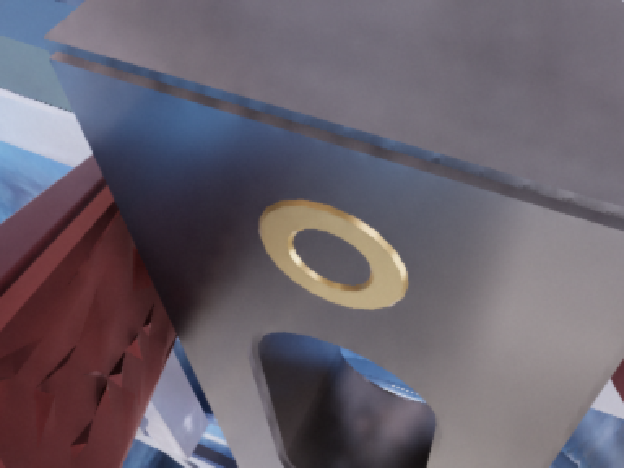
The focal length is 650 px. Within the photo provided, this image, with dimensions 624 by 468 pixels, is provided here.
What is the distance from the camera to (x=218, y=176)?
0.044m

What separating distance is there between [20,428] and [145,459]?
41.2cm

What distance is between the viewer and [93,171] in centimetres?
6.4

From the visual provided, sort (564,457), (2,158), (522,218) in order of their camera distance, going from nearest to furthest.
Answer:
(522,218)
(564,457)
(2,158)

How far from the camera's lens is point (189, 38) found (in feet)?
0.137

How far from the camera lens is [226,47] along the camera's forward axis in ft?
0.134

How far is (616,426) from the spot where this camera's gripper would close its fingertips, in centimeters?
11.6

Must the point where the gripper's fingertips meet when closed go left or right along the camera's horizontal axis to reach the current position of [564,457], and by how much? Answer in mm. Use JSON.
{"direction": "right", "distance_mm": 53}

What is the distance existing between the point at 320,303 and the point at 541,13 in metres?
0.026

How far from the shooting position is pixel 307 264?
4.7cm

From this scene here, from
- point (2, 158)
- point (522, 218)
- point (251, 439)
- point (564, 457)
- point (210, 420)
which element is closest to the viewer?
point (522, 218)

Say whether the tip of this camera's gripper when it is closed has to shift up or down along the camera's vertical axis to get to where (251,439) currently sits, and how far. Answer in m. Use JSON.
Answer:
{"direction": "down", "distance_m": 0.029}

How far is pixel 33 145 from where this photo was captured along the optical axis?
13.5 cm

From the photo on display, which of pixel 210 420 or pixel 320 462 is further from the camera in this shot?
pixel 210 420

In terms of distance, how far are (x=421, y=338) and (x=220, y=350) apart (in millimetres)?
27

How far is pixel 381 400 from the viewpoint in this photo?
0.104m

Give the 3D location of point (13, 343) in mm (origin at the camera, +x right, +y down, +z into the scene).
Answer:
(-18, 7, 41)

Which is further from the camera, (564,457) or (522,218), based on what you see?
(564,457)

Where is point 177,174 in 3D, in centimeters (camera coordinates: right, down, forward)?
(-0.9, -0.4, 4.6)

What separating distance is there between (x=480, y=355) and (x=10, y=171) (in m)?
0.197

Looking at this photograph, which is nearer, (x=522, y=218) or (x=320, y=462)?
(x=522, y=218)

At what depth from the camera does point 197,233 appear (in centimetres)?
5.1

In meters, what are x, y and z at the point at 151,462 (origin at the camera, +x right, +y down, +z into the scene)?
(-0.101, 0.145, 0.421)

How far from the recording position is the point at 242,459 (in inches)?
3.91

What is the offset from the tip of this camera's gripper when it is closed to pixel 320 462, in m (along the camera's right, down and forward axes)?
(-0.006, 0.035, 0.020)

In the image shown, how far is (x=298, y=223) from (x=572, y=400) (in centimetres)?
2.3

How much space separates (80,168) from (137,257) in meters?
0.011
